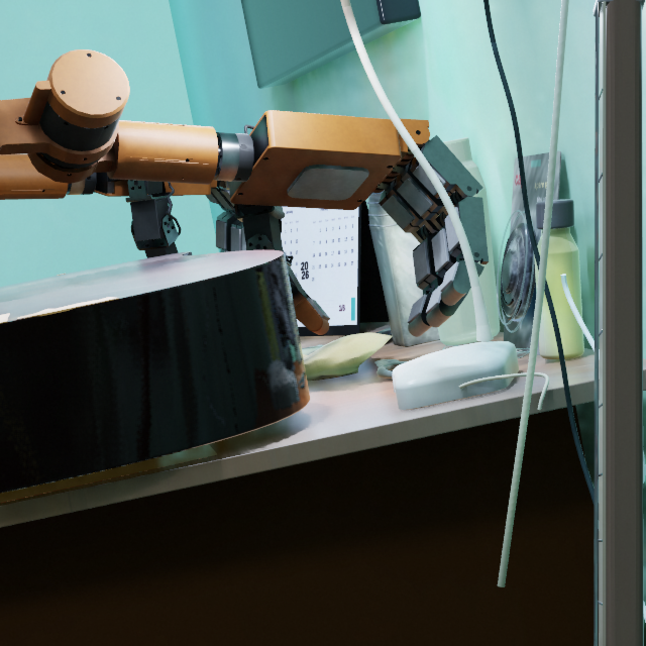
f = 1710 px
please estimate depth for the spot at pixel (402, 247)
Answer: 1.77 m
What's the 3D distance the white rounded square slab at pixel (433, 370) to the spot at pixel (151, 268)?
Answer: 0.27 m
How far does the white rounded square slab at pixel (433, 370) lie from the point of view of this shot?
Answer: 1.34 m
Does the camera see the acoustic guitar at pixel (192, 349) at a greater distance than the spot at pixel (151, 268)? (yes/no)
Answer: No
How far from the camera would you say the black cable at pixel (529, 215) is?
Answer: 1.20 m
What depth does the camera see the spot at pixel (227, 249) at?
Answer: 2.03 m
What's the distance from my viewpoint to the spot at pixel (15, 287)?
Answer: 1.58 m
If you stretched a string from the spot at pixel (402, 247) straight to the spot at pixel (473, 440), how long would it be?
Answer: 0.42 m
